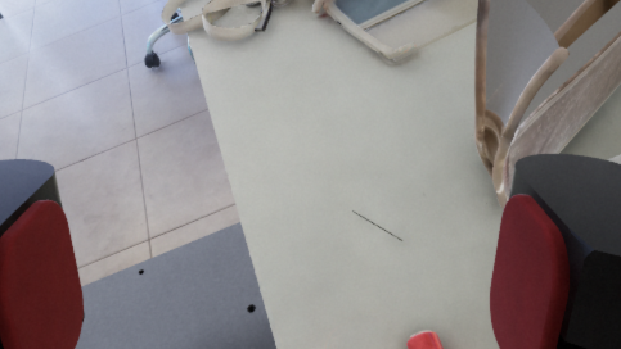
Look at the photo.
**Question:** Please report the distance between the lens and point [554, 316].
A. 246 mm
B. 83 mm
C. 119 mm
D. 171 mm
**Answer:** B

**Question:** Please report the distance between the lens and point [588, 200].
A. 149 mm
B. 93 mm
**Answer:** B

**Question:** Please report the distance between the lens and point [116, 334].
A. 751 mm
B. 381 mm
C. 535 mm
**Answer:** A

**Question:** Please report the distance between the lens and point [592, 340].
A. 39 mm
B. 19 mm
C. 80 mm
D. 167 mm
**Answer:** C

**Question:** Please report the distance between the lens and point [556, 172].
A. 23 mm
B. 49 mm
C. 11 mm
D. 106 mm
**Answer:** D

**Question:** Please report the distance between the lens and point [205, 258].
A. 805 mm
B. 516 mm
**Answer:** A

